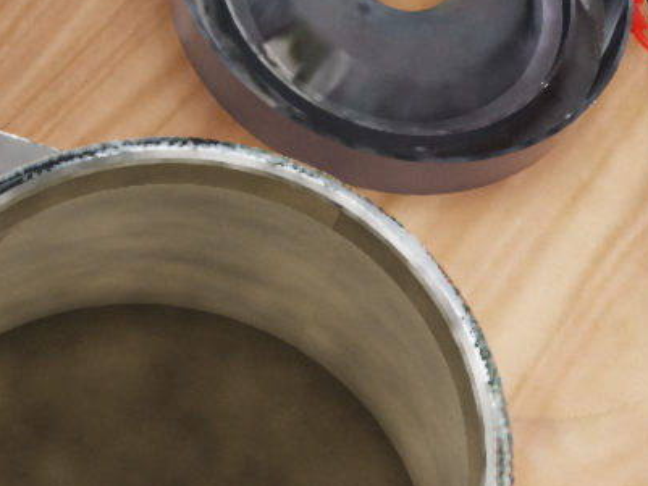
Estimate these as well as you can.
Input: Tell me the distance between the point at 25,259 and the point at 128,170. Give it in cm. Digits only.
Output: 9.4
Input: Please tell me whether the point at 180,7 or the point at 256,302 is farther from the camera.
Output: point at 180,7
Input: distance the point at 248,352 and the point at 180,7
Give it in cm. Digits only.
Output: 11.4
Input: depth check: the point at 477,129 vs the point at 291,273, which is farther
Output: point at 477,129
Input: Depth of the point at 248,352 from the viewer (cm)? Digits only.
Output: 35.3
Input: Which one is more in the foreground, the point at 25,259 or the point at 128,170?
Output: point at 128,170
Input: Compute the norm of the vector from the point at 477,129 to the point at 291,273. Give it in cm. Digits only.
Output: 13.0
